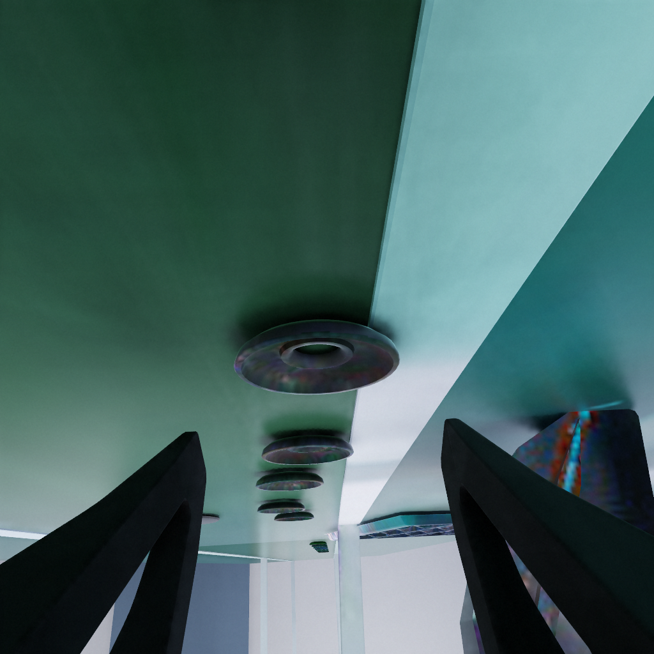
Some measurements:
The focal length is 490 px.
Along the approach direction, how far is the spot at pixel (51,368) past the fingertips in inches? Tell me briefly. 1.1 in forward.
Along the approach direction, how far is the spot at pixel (140,308) past the fingertips in inches? Tell me briefly. 0.4 in forward.
Along the approach direction, how far is the spot at pixel (532,585) past the fingertips in inches? Tell me briefly. 0.9 in forward.
left/right distance from the fingertips to the spot at pixel (140,308)
Give it in inches. Tell me briefly. It's 1.5 in to the left.
